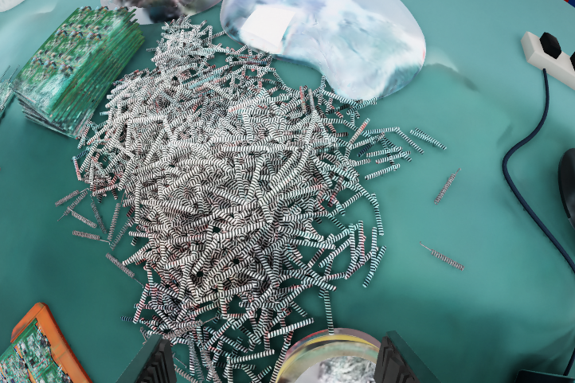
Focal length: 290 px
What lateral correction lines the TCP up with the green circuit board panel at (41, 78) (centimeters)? 31.2 to the left
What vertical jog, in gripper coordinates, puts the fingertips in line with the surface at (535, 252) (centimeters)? 2.3 down
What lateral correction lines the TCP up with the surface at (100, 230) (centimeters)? 17.9 to the left
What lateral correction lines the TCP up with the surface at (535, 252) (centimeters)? 29.2 to the right
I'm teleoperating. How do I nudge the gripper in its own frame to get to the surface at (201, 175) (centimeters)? 5.9 to the left, then 6.3 up, then 15.5 forward
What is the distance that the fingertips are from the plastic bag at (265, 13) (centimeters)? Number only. 38.0
